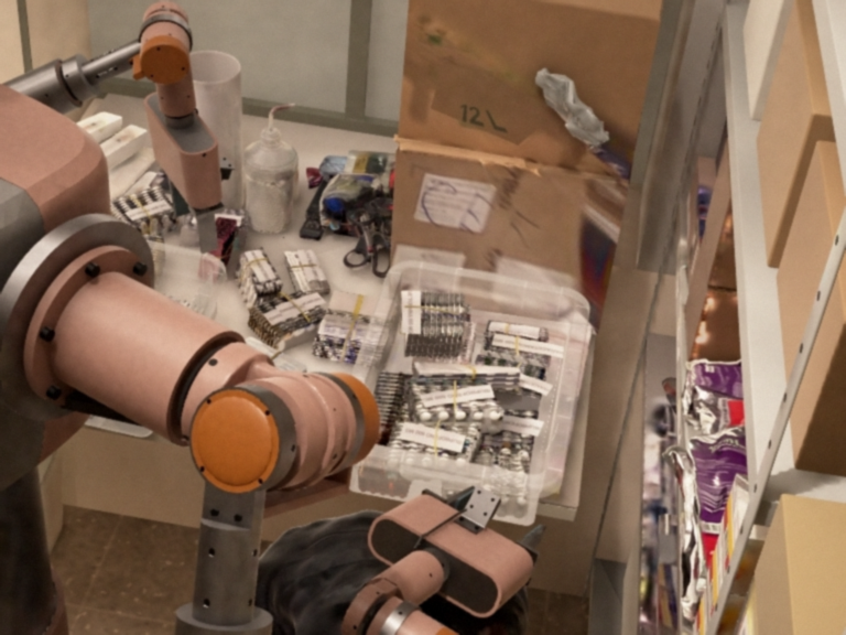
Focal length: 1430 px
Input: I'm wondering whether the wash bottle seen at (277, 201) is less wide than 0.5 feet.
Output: Yes
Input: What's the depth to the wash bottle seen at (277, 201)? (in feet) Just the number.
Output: 6.7
